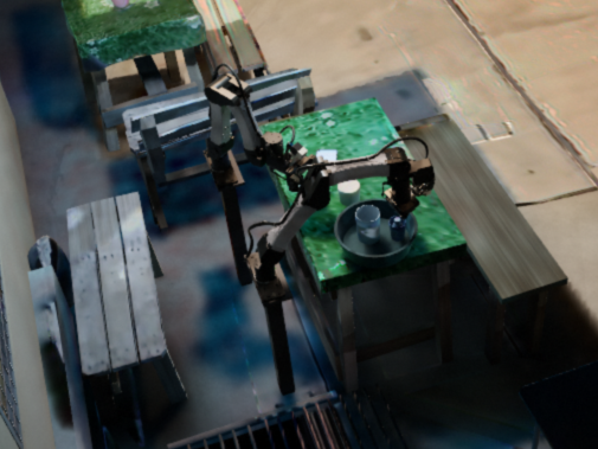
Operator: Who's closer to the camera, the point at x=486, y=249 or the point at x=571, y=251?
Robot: The point at x=486, y=249 is closer.
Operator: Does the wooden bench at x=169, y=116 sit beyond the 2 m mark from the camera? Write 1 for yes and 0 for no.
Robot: 1
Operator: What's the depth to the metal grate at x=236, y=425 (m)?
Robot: 3.25 m or so.
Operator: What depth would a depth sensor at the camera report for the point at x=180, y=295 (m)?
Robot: It's about 3.73 m away.
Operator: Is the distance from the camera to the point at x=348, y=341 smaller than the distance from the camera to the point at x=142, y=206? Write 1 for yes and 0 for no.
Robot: 1
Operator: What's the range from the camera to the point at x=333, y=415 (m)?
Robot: Somewhere near 3.26 m.
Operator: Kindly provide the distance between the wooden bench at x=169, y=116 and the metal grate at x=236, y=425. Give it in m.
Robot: It comes to 1.15 m.
